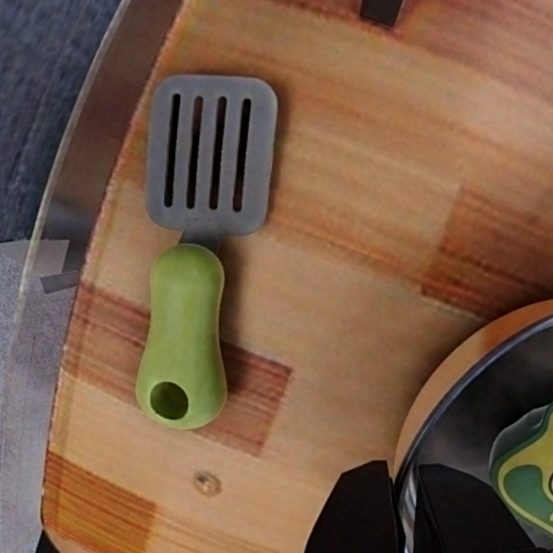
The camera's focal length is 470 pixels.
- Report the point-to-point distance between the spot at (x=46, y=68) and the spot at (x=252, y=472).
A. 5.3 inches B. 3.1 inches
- A.
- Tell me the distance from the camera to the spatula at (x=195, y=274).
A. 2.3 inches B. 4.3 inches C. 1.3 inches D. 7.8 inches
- B.
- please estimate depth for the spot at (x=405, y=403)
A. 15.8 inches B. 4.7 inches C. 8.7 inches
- B.
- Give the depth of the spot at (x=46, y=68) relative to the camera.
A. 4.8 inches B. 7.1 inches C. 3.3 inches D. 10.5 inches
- A.
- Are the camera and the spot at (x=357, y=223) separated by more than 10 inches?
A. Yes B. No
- B.
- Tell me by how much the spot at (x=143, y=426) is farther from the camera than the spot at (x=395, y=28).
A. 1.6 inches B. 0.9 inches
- B.
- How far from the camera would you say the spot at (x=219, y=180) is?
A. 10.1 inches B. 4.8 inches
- B.
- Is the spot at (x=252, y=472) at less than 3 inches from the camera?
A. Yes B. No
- B.
